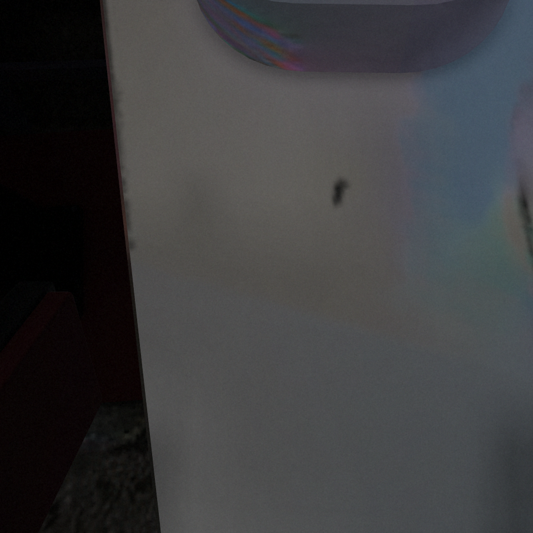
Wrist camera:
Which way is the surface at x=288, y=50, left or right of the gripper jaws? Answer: The surface at x=288, y=50? left.
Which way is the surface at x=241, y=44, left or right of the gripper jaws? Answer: The surface at x=241, y=44? left.
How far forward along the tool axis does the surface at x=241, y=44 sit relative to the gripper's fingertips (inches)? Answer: 3.3 in.
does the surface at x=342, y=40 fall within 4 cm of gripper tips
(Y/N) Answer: N
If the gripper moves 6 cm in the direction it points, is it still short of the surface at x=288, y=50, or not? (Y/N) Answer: Y
